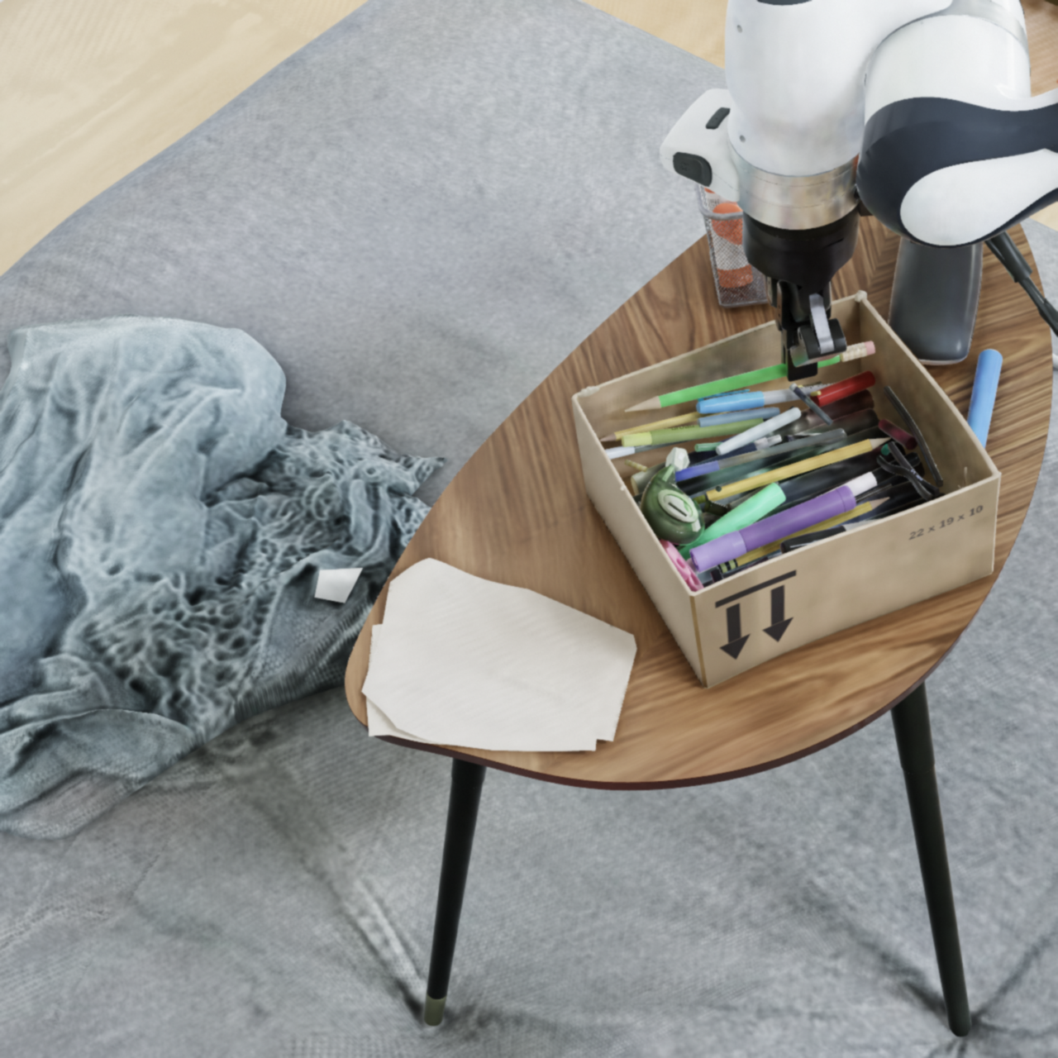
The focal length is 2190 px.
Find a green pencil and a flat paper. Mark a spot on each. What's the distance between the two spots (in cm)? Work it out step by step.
Green pencil: pixel (673, 399), depth ≈ 153.3 cm
Flat paper: pixel (488, 695), depth ≈ 150.2 cm
Offset across the image ≈ 24.2 cm
Depth offset = 153.3 - 150.2 = 3.1 cm
Straight-line distance = √(offset across the image² + depth offset²) = √(24.2² + 3.1²) = 24.4 cm
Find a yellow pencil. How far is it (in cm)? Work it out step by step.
Pixel: (812, 465)
Opposite edges: (707, 497), (890, 438)
Span in pixels = √((890 - 707)² + (497 - 438)²) = 192 px
True span ≈ 13.5 cm
Depth = focal length × true span / span in pixels = 2190 × 13.5 / 192 = 154.0 cm
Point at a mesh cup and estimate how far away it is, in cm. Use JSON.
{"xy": [745, 297], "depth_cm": 173.1}
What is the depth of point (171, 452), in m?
2.177
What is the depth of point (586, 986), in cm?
187.7
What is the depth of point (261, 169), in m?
2.561
